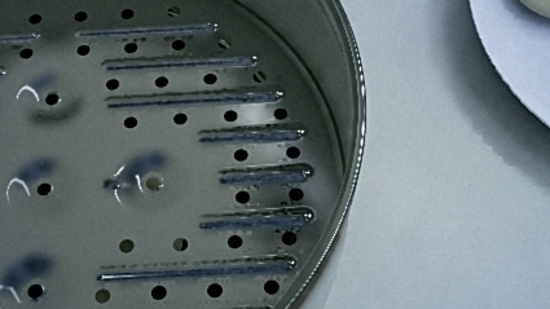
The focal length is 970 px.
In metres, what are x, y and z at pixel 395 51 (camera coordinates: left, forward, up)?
(-0.086, 0.697, 0.074)

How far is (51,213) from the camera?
447 mm

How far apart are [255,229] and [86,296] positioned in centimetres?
8.1

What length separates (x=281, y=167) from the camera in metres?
0.46

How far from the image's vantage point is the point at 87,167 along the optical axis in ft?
1.50

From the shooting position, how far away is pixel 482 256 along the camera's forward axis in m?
0.61

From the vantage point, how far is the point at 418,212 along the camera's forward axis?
63.0 centimetres

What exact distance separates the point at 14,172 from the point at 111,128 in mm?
51

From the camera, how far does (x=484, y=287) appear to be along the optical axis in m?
0.60

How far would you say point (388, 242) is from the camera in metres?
0.62

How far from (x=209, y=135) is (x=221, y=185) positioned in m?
0.03

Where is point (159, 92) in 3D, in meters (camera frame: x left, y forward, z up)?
(0.057, 0.480, 0.031)

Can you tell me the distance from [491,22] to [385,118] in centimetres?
10.3

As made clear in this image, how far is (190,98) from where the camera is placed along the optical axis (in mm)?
477

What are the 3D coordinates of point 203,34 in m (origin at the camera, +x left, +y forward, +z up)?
(0.037, 0.499, 0.062)

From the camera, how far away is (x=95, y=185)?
0.45 m

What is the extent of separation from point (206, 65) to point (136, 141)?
0.182ft
